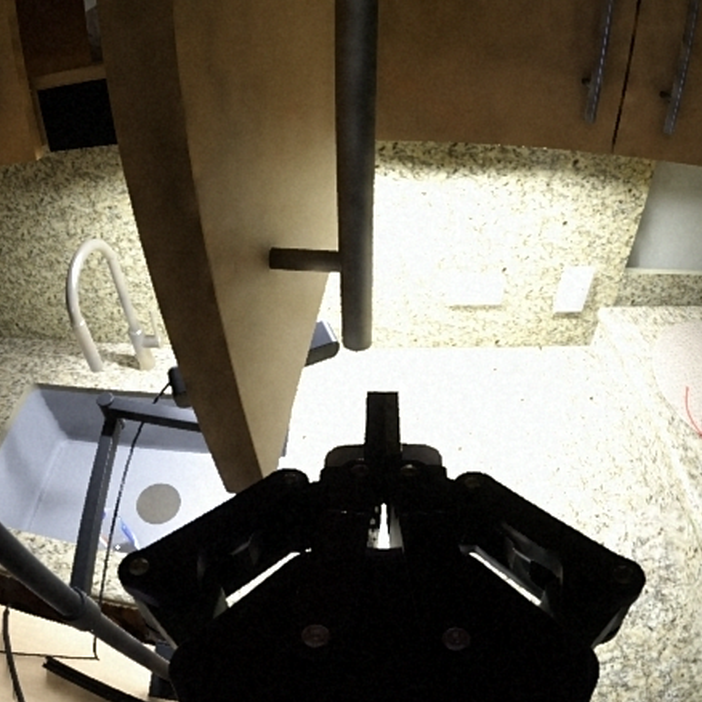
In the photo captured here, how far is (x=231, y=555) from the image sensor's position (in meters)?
0.12

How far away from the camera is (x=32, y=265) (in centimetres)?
98.3

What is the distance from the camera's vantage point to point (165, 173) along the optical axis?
10.2 cm

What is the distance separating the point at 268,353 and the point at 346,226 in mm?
55

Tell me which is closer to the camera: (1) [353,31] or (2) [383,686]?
(2) [383,686]

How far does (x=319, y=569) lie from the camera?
0.10 meters

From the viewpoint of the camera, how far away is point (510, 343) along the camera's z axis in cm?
109.4

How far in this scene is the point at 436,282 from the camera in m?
0.98

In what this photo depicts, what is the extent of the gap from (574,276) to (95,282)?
40.80 inches

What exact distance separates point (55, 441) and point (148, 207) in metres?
1.29

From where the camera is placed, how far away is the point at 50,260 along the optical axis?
3.194ft

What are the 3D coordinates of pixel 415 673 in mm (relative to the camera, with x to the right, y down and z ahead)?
(11, 61, 80)

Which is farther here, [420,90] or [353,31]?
[420,90]

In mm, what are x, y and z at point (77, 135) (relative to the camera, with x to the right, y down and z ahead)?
(-335, -247, 501)

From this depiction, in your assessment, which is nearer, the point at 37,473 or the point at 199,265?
the point at 199,265

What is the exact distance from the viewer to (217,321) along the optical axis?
0.13 meters

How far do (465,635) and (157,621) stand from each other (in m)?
0.07
